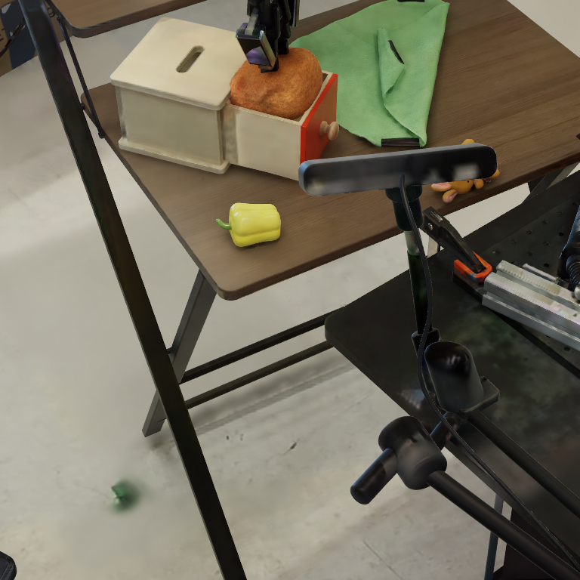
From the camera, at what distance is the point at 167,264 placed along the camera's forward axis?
2.543 meters

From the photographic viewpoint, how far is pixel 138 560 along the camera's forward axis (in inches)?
81.03

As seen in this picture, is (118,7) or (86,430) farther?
(86,430)

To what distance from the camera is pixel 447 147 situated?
1165 mm

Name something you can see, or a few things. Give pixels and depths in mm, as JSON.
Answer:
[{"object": "wooden box", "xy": [186, 120], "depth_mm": 1582}, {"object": "puffy orange square", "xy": [250, 85], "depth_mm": 1542}, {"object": "yellow pepper", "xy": [266, 224], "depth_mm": 1500}]

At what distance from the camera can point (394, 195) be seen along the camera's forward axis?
115.5cm

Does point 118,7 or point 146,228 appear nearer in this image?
point 118,7

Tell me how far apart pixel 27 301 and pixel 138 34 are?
0.914m

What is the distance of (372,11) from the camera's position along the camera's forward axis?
1.860 meters

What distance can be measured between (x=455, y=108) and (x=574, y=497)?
26.45 inches

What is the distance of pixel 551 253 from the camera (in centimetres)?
145.6

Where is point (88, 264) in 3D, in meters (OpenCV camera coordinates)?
(-0.398, -0.050, 2.553)

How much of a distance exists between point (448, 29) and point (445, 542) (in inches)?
31.69

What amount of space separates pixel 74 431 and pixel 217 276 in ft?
2.827

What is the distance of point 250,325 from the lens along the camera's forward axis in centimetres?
241.5

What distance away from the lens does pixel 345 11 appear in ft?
6.137

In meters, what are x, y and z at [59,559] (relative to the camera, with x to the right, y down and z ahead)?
(-0.369, 0.431, 2.067)

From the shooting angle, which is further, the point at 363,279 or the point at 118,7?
the point at 363,279
